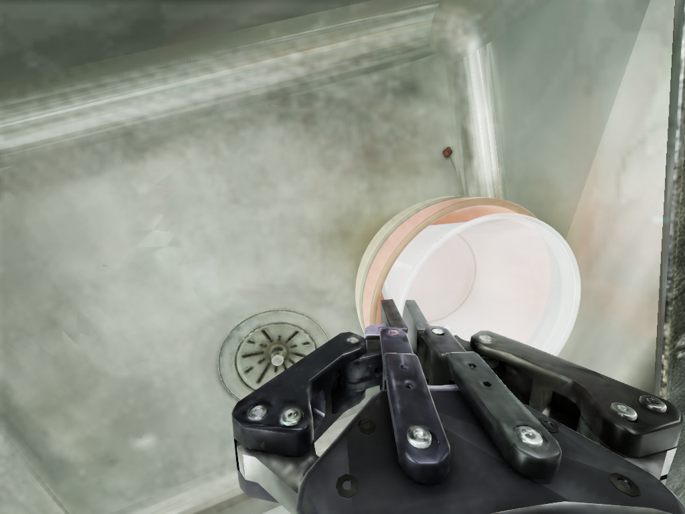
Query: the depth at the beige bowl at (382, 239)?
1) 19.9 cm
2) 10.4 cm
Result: 1
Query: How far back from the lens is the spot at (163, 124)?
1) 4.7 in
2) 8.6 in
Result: 2
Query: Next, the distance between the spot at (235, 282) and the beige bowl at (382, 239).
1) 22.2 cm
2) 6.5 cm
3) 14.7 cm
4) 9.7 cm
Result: 3
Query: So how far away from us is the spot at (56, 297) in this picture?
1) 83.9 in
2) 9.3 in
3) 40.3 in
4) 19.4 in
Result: 2
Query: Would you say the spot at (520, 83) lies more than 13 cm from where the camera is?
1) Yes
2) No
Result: 1
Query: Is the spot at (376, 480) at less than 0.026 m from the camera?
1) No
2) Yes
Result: 1
